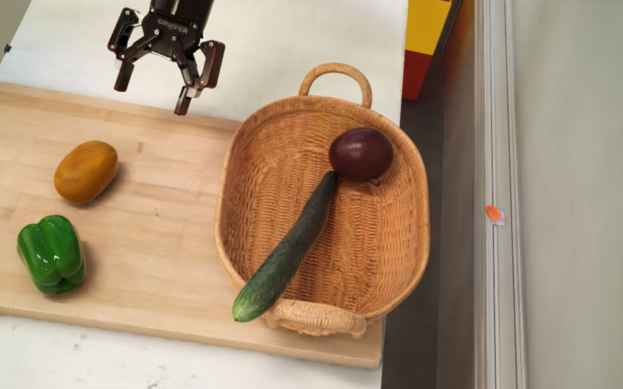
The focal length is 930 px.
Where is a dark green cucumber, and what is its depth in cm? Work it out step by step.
Position in the image: (303, 236)
Edges: (279, 242), (303, 260)
Size in pixels = √((303 − 279)² + (260 − 242)²) = 30 px
True size ≈ 3.7 cm
Distance from the camera = focal length × true size / size in pixels = 930 × 3.7 / 30 = 114.7 cm
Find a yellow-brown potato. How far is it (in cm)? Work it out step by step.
Position in the image: (83, 169)
Edges: (61, 196), (111, 145)
Size in pixels = √((111 − 61)² + (196 − 145)²) = 71 px
True size ≈ 9.3 cm
Distance from the camera = focal length × true size / size in pixels = 930 × 9.3 / 71 = 121.8 cm
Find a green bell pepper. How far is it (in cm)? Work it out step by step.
Position in the image: (50, 274)
Edges: (38, 222), (69, 291)
Size in pixels = √((69 − 38)² + (291 − 222)²) = 76 px
True size ≈ 9.1 cm
Distance from the camera = focal length × true size / size in pixels = 930 × 9.1 / 76 = 111.4 cm
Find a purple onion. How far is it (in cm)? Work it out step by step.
Position in the image: (367, 149)
Edges: (333, 140), (389, 168)
Size in pixels = √((389 − 333)² + (168 − 140)²) = 63 px
True size ≈ 8.5 cm
Distance from the camera = focal length × true size / size in pixels = 930 × 8.5 / 63 = 125.5 cm
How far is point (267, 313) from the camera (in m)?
1.059
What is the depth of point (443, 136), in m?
2.208
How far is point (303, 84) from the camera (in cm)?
128.1
